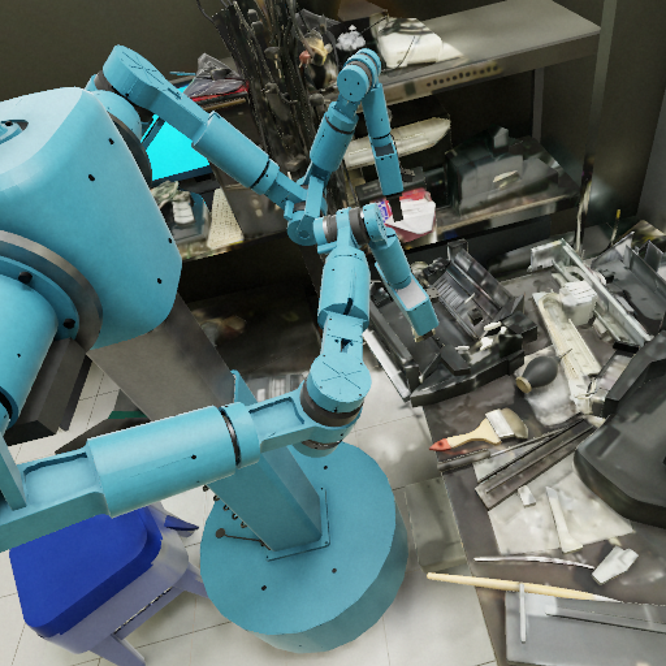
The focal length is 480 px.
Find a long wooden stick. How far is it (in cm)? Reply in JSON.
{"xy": [565, 593], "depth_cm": 70.0}
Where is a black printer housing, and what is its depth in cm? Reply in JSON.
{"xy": [628, 481], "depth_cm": 73.7}
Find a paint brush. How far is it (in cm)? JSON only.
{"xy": [491, 426], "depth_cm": 90.8}
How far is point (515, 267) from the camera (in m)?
1.835
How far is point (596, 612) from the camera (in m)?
0.671
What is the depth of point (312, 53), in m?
1.102
